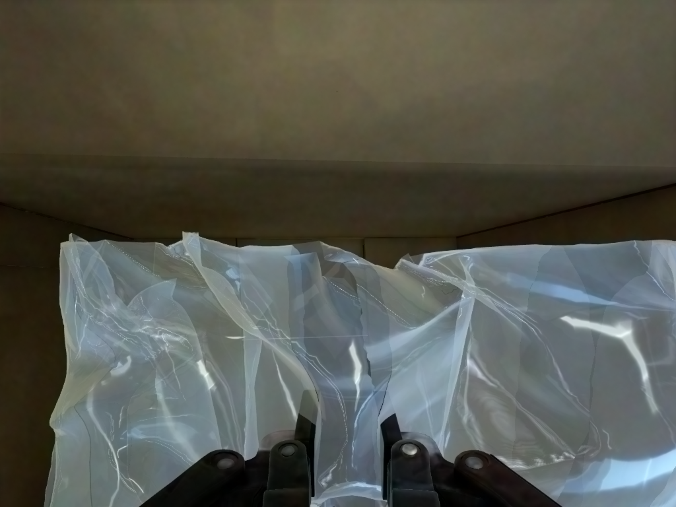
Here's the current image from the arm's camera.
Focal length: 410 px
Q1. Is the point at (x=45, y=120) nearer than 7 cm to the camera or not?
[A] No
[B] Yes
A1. [A] No

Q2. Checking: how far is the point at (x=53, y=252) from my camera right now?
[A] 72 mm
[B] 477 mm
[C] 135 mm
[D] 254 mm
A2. [D] 254 mm

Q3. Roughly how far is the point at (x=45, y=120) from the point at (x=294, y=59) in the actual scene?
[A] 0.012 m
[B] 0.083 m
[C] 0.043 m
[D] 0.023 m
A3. [B] 0.083 m

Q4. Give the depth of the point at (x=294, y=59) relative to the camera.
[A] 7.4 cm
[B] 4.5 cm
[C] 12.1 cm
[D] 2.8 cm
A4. [C] 12.1 cm

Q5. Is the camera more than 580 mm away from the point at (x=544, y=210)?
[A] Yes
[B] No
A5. [B] No

